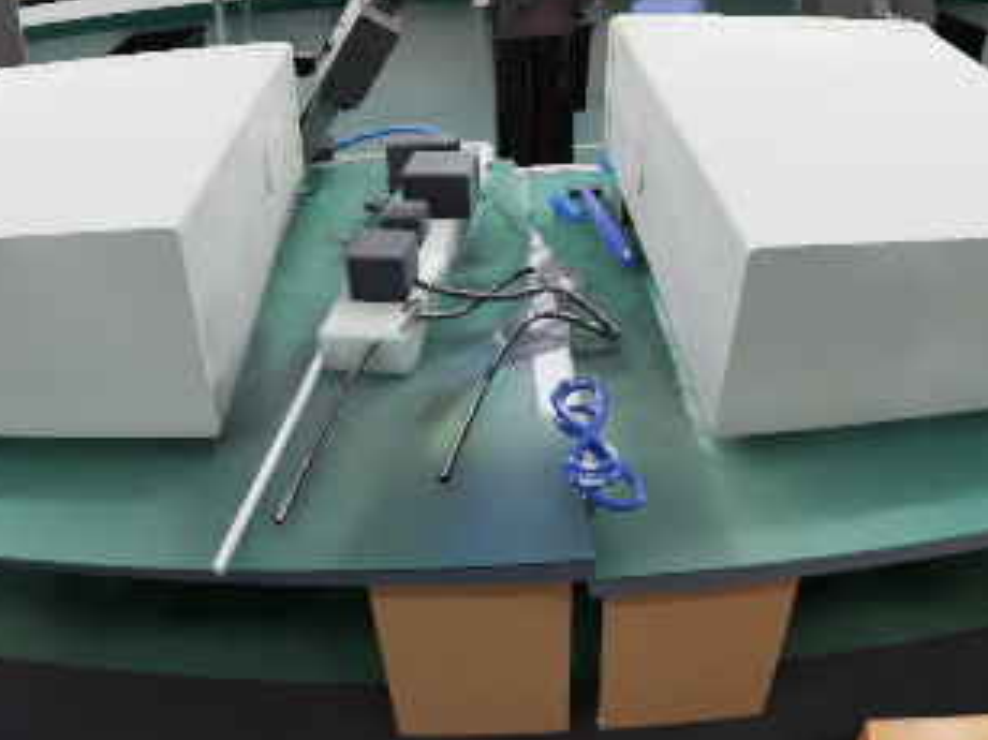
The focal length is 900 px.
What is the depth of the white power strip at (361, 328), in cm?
62.0
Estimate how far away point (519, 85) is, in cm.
163.9
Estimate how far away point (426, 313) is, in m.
0.598
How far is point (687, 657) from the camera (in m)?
0.497
